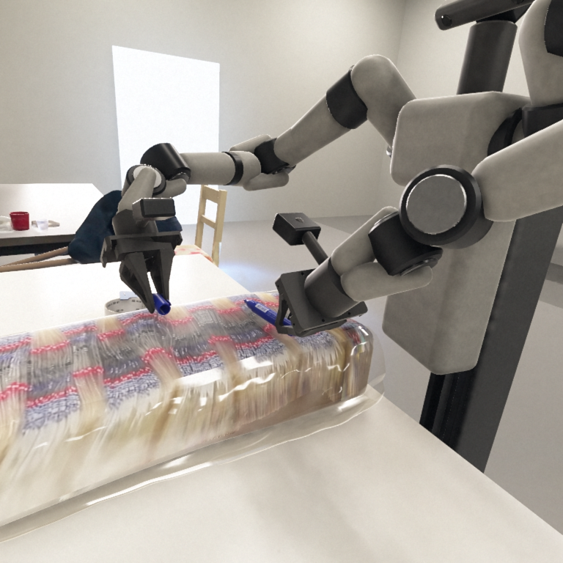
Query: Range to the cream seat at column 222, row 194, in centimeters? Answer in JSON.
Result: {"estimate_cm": 226.6}
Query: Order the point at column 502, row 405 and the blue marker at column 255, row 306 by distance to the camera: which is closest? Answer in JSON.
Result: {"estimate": "blue marker at column 255, row 306"}
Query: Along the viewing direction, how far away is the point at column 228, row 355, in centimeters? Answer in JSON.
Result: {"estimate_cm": 47.8}
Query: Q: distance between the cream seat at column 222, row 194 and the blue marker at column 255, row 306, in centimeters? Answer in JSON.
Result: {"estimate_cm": 182.3}
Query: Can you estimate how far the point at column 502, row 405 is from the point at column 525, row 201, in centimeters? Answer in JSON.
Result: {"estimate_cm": 61.3}
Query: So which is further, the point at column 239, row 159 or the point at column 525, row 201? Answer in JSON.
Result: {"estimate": "point at column 239, row 159"}
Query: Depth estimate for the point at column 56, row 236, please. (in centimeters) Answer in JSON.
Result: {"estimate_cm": 172.9}
